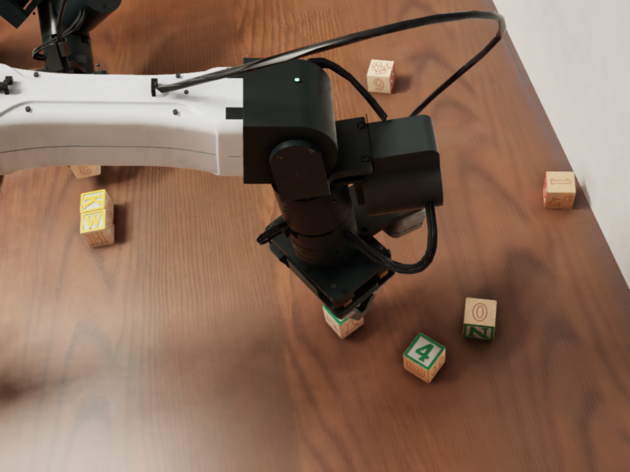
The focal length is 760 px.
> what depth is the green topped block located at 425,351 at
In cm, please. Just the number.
72.0
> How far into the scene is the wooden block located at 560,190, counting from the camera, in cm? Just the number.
80.8
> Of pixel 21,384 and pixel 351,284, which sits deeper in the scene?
pixel 21,384
